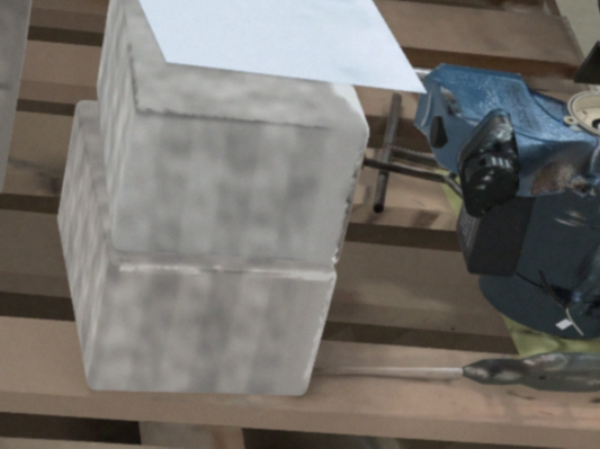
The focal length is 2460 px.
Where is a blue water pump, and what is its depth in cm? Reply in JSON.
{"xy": [567, 222], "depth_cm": 200.8}
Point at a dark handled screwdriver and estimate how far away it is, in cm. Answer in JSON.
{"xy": [594, 378], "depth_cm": 198.3}
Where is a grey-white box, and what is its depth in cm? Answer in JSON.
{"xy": [197, 145], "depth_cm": 177.3}
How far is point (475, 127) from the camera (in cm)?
194.8
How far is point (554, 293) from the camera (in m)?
2.043
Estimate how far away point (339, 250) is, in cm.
184.6
